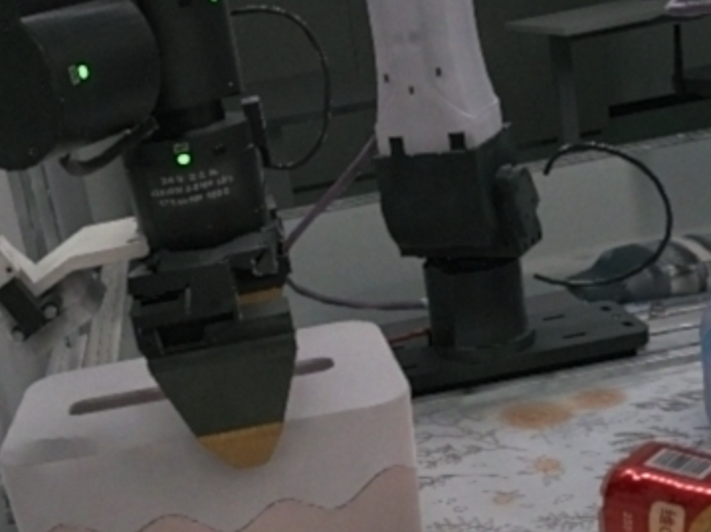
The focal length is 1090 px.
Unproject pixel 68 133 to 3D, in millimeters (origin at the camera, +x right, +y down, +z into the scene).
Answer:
(-98, -45, 365)

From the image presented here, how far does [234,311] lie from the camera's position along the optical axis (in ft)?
1.392

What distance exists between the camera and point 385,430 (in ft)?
1.569

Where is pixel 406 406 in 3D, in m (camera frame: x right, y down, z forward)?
(0.021, 0.062, 0.487)

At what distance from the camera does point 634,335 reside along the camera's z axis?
0.720 m

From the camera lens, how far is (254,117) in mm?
452

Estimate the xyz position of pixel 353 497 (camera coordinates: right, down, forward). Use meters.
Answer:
(-0.002, 0.103, 0.485)

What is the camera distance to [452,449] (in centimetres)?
62.7

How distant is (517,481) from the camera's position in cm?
58.1

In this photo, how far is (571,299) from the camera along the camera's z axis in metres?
0.828

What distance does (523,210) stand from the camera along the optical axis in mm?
674

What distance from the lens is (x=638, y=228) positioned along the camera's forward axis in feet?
3.321
